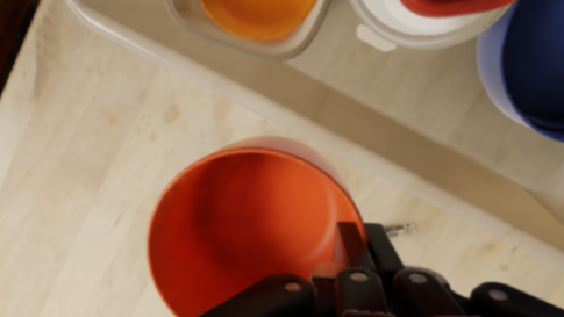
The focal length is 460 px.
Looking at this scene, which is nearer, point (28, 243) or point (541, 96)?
point (541, 96)

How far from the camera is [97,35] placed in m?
0.319

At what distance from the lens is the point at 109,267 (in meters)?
0.364

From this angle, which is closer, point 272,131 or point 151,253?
point 151,253

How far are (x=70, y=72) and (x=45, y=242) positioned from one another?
0.135 metres

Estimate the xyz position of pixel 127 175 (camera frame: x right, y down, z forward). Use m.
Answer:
(-0.115, 0.013, 0.344)

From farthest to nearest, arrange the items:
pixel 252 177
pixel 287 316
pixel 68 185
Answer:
pixel 68 185 → pixel 252 177 → pixel 287 316

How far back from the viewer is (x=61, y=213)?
35.5 centimetres

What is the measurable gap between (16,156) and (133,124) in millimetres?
94

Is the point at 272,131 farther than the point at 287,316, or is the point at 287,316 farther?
the point at 272,131

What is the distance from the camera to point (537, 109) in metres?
0.302

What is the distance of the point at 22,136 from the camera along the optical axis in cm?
34.1

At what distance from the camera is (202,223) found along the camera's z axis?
0.197 metres

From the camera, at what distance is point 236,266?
0.201 m

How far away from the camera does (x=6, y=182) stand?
0.351 m

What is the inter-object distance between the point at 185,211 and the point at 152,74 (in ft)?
0.551

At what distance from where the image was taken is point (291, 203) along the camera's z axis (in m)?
0.194

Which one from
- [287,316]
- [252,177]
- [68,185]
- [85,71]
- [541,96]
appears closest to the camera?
[287,316]

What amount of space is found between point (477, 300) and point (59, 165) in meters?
0.316

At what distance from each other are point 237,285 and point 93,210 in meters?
0.201

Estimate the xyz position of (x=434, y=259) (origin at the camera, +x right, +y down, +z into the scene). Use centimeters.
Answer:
(11.4, 7.6, 34.9)

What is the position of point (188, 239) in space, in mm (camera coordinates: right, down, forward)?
(-38, 33, 188)

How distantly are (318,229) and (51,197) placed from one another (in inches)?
9.68
